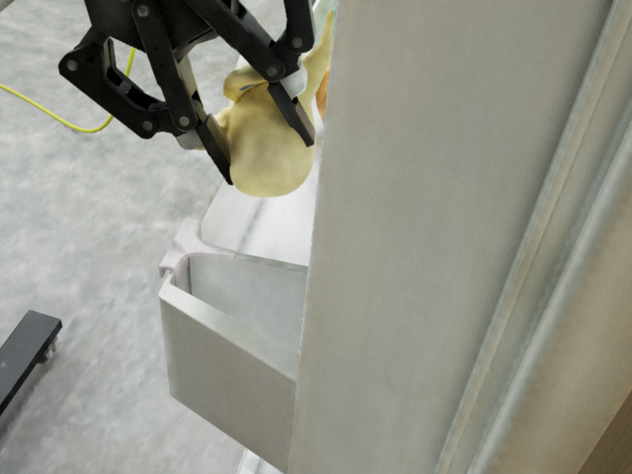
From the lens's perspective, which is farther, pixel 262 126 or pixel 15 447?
pixel 15 447

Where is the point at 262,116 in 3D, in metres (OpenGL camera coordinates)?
(-0.028, 0.063, -0.418)

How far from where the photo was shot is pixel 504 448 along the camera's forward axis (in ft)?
1.034

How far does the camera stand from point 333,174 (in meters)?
0.282

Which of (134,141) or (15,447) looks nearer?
(15,447)

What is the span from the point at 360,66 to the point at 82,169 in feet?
5.750

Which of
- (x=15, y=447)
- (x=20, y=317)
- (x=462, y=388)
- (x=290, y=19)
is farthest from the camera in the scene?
(x=20, y=317)

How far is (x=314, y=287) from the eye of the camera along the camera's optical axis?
12.90 inches

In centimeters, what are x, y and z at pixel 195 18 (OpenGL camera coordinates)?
(-5.8, 10.6, -39.0)

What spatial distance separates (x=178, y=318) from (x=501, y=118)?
22.9 cm

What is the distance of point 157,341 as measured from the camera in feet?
5.148

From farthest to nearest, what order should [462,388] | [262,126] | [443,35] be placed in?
[262,126]
[462,388]
[443,35]

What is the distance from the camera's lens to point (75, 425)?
4.696 ft

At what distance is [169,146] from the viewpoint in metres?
1.974

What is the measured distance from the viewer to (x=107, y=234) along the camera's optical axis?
175.9cm

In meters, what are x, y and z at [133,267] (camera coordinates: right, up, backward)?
(-0.385, -0.065, -1.697)

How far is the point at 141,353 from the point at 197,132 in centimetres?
119.6

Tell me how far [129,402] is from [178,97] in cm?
116.3

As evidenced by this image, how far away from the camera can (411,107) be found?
252 mm

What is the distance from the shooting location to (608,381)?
0.891 ft

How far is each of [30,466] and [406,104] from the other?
131.0cm

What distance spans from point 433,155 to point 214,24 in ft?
0.544

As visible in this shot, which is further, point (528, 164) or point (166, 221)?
point (166, 221)
